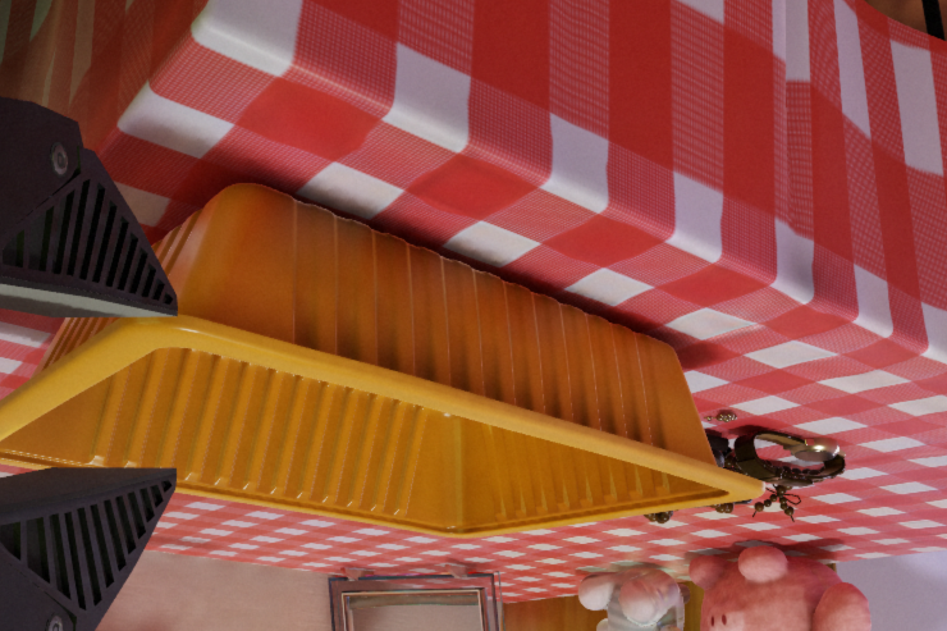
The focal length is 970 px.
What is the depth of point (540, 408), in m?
0.323
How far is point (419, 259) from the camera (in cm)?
31.6
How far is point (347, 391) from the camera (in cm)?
47.2
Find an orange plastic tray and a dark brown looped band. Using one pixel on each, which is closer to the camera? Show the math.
Orange plastic tray: pixel (501, 389), depth ≈ 31.4 cm
Dark brown looped band: pixel (748, 452), depth ≈ 50.7 cm
Comparison: 31.4 < 50.7
Answer: orange plastic tray
